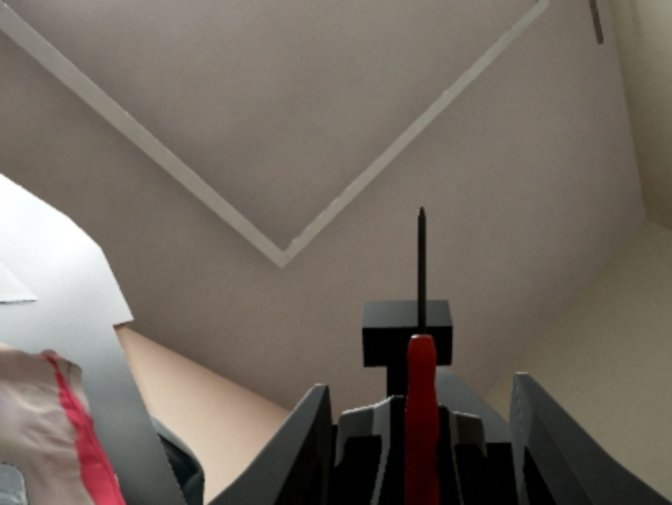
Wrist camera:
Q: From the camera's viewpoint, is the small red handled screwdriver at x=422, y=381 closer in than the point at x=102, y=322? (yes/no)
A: Yes
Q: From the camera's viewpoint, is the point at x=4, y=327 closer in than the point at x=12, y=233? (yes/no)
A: Yes
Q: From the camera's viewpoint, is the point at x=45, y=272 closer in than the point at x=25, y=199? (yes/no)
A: Yes
